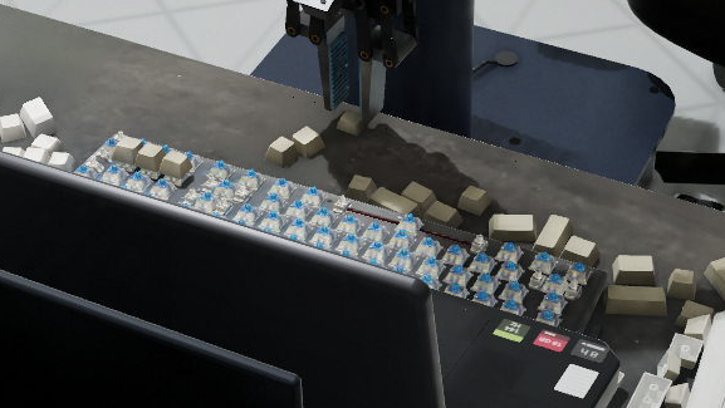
The spot at (329, 301) or the spot at (367, 221): which one is farther away from the camera? Answer in a sentence. As for the spot at (329, 301) and the spot at (367, 221), the farther away is the spot at (367, 221).
Which lies at the greater depth: the spot at (408, 193) or the spot at (677, 162)? Answer in a sentence. Between the spot at (408, 193) and the spot at (677, 162), the greater distance from the camera belongs to the spot at (677, 162).
Which is nearer in depth, the spot at (670, 360) or the spot at (24, 137)? Answer in a sentence. In the comparison between the spot at (670, 360) and the spot at (24, 137), the closer to the camera is the spot at (670, 360).
Is the spot at (417, 237) nearer than 90 cm to the camera or not? Write 1 for yes and 0 for no. 0
Can you measure the spot at (24, 137) to the spot at (417, 237)? Answer in centimeters. Answer in a sentence. The distance of the spot at (24, 137) from the spot at (417, 237) is about 32.2 cm.
